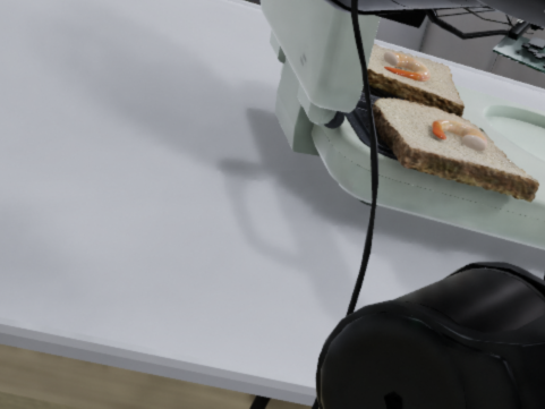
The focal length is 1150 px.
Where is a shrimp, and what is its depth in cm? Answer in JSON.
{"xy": [476, 136], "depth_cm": 87.6}
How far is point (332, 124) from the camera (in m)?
0.870
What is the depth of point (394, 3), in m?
0.472
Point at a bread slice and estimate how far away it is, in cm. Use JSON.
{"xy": [410, 131], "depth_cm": 86.8}
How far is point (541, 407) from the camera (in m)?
0.349
